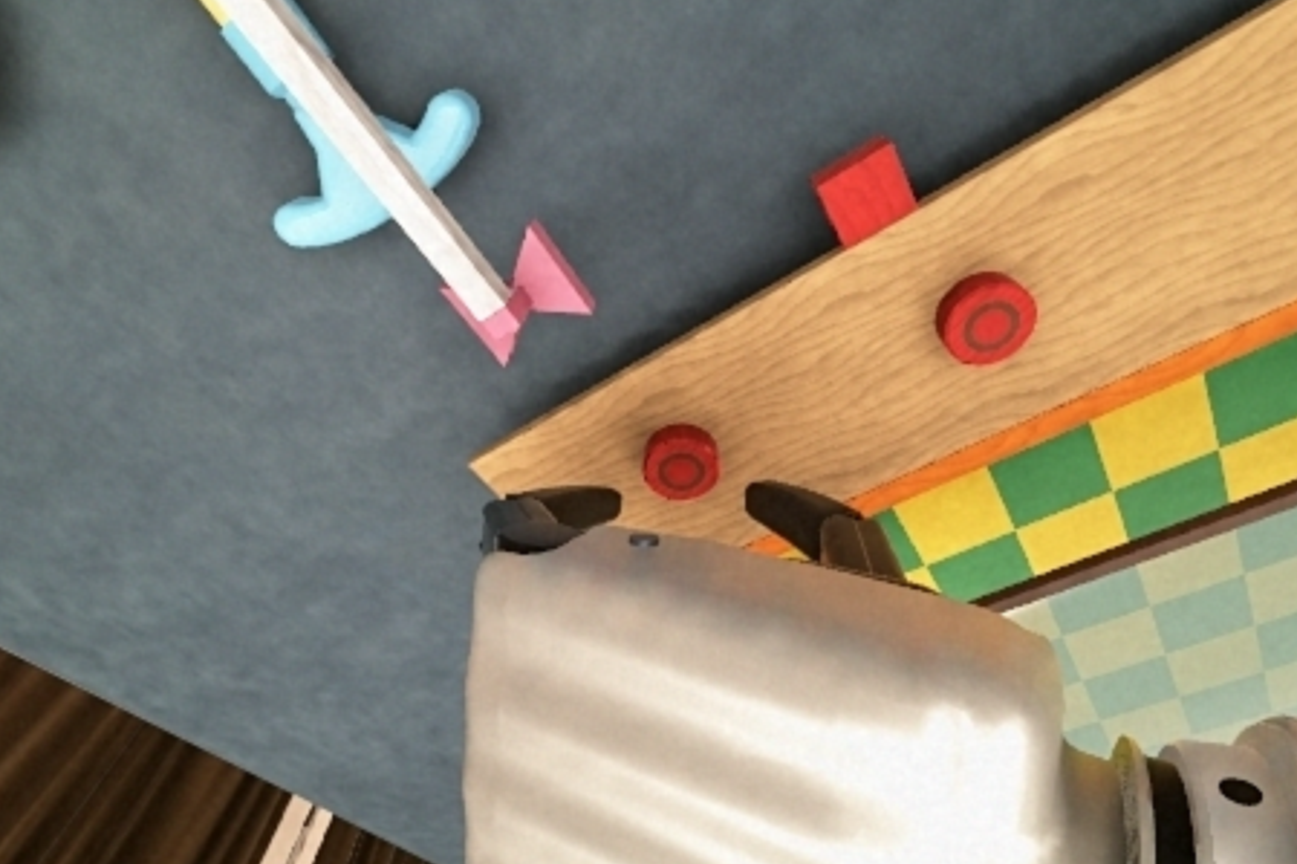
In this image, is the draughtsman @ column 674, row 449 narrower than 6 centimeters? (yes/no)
yes
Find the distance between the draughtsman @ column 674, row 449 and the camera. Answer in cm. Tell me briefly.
That's 21.9 centimeters.
